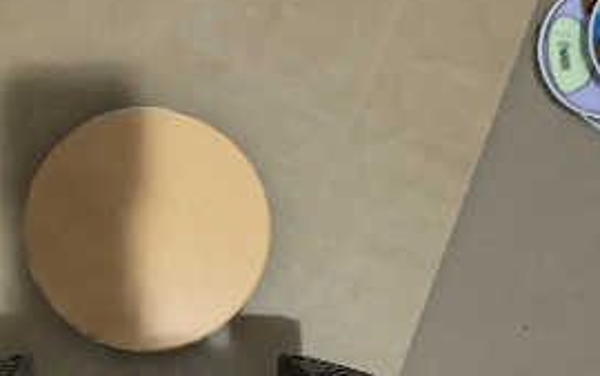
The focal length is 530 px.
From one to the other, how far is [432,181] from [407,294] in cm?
4.8

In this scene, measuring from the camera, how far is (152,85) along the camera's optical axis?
222 mm

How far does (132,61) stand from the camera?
222 millimetres

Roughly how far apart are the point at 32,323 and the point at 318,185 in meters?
0.129

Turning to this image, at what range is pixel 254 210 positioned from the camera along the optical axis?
0.663 ft

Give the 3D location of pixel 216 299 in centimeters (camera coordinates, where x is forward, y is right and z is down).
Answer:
(18.9, -3.1, 4.0)

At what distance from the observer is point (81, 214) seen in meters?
0.183

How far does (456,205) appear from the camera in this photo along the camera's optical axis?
0.244 m

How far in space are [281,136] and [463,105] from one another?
0.076m

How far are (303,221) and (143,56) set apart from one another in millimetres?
95

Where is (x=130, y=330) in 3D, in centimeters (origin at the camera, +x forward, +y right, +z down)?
(17.7, -6.0, 5.0)

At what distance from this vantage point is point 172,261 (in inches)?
7.41

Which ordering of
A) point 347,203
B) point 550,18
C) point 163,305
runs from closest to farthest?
point 163,305
point 347,203
point 550,18

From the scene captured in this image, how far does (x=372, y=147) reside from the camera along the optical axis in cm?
24.1

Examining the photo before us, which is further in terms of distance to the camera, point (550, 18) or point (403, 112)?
point (550, 18)

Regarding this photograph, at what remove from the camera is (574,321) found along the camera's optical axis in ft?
0.808
